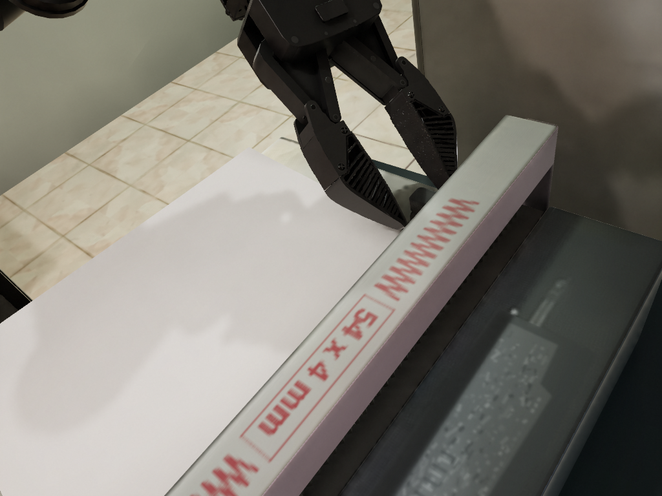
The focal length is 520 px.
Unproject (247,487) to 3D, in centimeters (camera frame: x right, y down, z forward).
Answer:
(-3.0, 8.6, 18.7)

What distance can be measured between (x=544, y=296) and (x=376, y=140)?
1.666 meters

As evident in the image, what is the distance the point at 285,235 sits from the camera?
37.9cm

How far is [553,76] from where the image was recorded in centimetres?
57.2

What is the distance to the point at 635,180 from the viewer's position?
0.594m

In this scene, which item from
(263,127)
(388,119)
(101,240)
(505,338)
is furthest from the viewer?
(263,127)

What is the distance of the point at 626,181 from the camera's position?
1.978 feet

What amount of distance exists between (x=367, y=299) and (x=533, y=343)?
3.71 inches

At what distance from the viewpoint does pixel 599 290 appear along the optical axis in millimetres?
276

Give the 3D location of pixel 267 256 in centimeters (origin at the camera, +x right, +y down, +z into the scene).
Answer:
(-4.5, 0.6, 36.8)

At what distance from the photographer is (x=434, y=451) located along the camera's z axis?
23.7cm

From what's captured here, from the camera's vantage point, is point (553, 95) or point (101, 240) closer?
point (553, 95)

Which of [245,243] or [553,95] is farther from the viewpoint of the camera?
[553,95]

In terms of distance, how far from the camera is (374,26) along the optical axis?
35.8cm

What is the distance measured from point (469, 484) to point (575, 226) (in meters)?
0.166

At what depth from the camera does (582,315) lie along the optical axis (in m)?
0.268

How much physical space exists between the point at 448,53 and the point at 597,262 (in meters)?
0.427

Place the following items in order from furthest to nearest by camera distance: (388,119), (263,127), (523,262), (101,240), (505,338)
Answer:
(263,127) > (388,119) > (101,240) > (523,262) > (505,338)

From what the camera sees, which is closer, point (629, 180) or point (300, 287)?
point (300, 287)

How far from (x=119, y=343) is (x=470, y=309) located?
0.733 ft

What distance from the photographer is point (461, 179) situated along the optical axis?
274 millimetres

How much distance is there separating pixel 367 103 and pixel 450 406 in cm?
194.2

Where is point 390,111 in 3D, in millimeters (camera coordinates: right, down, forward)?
(42, -97, 368)
